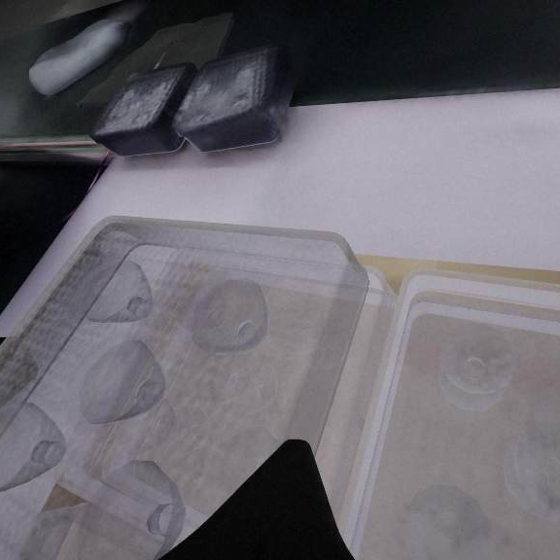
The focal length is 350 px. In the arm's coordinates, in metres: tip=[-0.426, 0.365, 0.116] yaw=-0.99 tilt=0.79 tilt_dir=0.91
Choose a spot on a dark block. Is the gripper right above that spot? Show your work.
Dark block: pixel (216, 112)
Going straight down, the gripper lands at: (358, 471)
Gap right in the picture ≈ -0.141 m
Gap up in the picture ≈ 0.302 m
Picture right, in the arm's axes = (cos(yaw), sin(yaw)) = (cos(-0.99), sin(-0.99)) = (0.549, -0.836)
Picture up, in the arm's axes = (-sin(yaw), cos(yaw)) = (0.836, 0.549)
Move = gap right × picture right + gap up × picture up = -0.141 × (0.549, -0.836) + 0.302 × (0.836, 0.549) = (0.175, 0.284) m
Goal = tip + move = (-0.426, 0.365) + (0.175, 0.284) = (-0.251, 0.649) m
Length of the move = √(0.175² + 0.284²) = 0.334 m
Lined up (within 0.02 m)? 0.334 ≥ 0.02, so no
